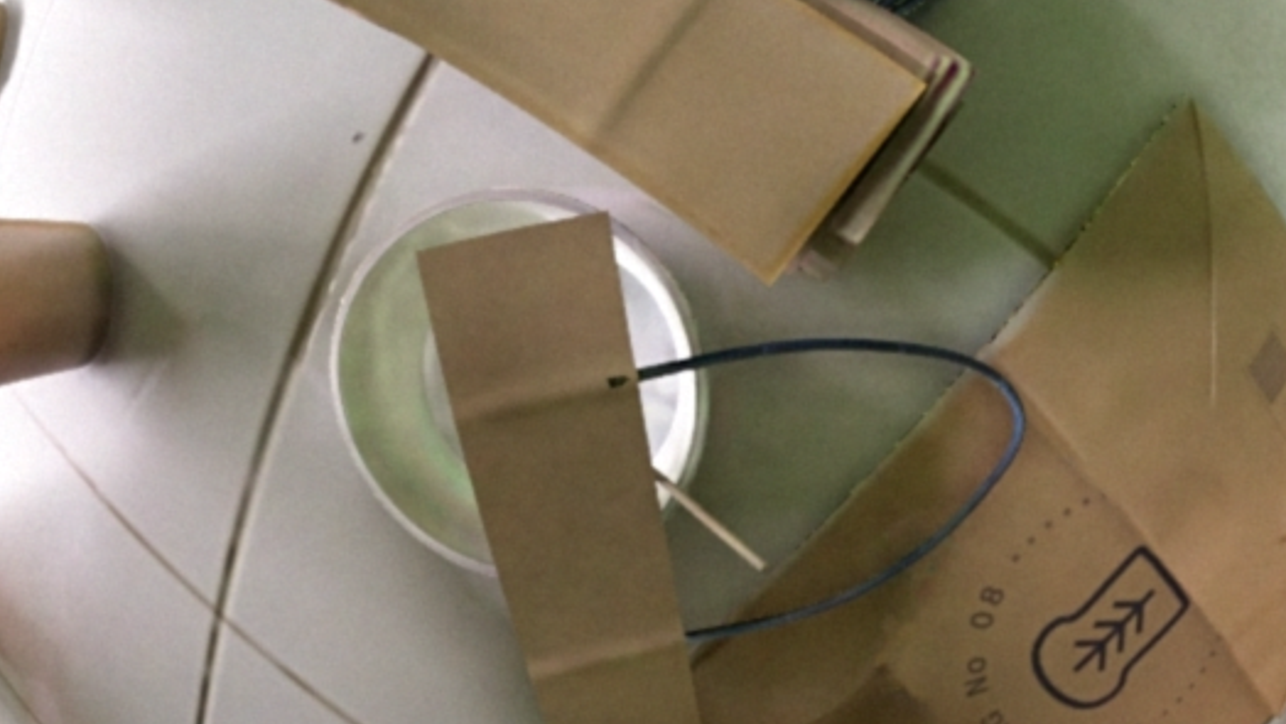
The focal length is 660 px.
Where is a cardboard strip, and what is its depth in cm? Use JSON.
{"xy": [555, 538], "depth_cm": 16.5}
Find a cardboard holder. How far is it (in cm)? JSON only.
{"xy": [948, 92], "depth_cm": 10.3}
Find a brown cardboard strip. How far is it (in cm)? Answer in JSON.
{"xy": [688, 33], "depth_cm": 10.1}
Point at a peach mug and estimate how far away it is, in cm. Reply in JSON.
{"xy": [38, 281], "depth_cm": 18.8}
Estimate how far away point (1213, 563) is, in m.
0.183
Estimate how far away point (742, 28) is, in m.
0.099
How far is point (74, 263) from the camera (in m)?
0.209
